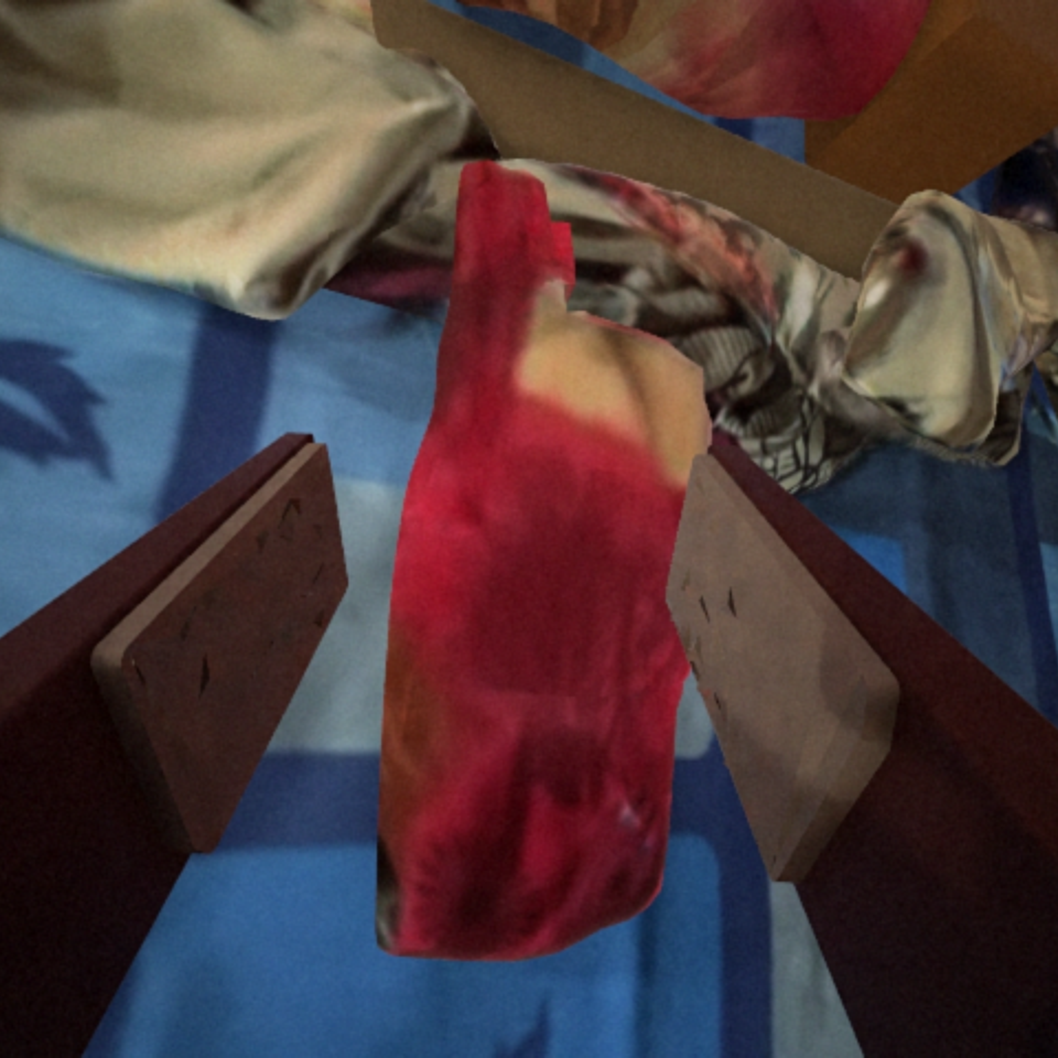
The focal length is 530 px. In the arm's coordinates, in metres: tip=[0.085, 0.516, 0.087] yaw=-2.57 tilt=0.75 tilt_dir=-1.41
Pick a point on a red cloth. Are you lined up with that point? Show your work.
Red cloth: pixel (547, 404)
Where the gripper would land, going straight down: (415, 565)
Error right in the picture ≈ 0.025 m
Error up in the picture ≈ 0.039 m
Picture right, in the arm's axes = (cos(yaw), sin(yaw)) = (cos(-2.57), sin(-2.57)) = (-0.841, -0.541)
Picture up, in the arm's axes = (-sin(yaw), cos(yaw)) = (0.541, -0.841)
Move = error right × picture right + error up × picture up = 0.025 × (-0.841, -0.541) + 0.039 × (0.541, -0.841) = (0.000, -0.046) m
Target = tip + move = (0.085, 0.516) + (0.000, -0.046) = (0.085, 0.470) m
Length of the move = √(0.000² + (-0.046)²) = 0.046 m
Lined up (within 0.02 m)? 0.046 ≥ 0.02, so no
